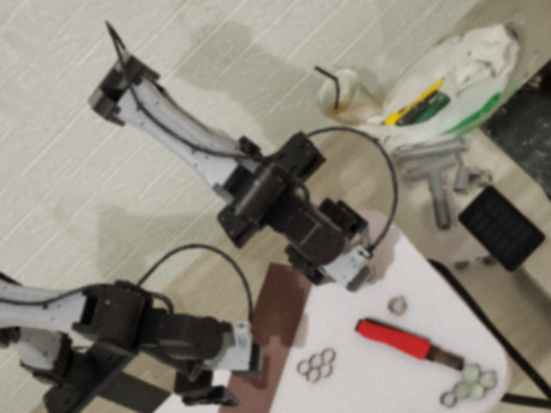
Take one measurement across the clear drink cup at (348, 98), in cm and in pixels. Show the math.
Actual size ≈ 12.5 cm
Endpoints: (322, 85), (381, 115)
Apparent size = sqrt((381 - 322)^2 + (115 - 85)^2) = 66 px
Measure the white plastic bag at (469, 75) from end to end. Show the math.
Actual size ≈ 28.3 cm
Endpoints: (380, 120), (519, 50)
Apparent size = sqrt((519 - 380)^2 + (120 - 50)^2) = 156 px
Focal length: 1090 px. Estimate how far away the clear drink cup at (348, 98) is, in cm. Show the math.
Depth = focal length * actual size / apparent size = 1090 * 12.5 / 66 = 206.4 cm
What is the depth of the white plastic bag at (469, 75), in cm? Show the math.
Depth = focal length * actual size / apparent size = 1090 * 28.3 / 156 = 197.7 cm
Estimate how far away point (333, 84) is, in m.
2.022
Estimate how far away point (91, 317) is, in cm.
142.8
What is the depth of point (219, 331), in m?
1.422
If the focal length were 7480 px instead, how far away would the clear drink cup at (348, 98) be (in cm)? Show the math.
Depth = focal length * actual size / apparent size = 7480 * 12.5 / 66 = 1416.7 cm
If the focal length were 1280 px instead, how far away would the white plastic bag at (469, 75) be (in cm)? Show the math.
Depth = focal length * actual size / apparent size = 1280 * 28.3 / 156 = 232.2 cm
